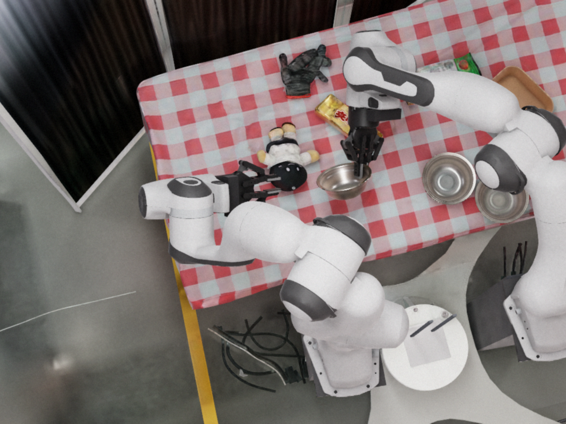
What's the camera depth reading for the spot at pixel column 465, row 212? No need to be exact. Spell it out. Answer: Three hundred two centimetres.
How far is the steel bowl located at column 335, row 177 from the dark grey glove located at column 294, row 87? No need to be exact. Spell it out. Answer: Twenty-nine centimetres.
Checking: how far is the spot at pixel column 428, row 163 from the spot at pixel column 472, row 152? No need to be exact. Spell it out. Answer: Thirteen centimetres.
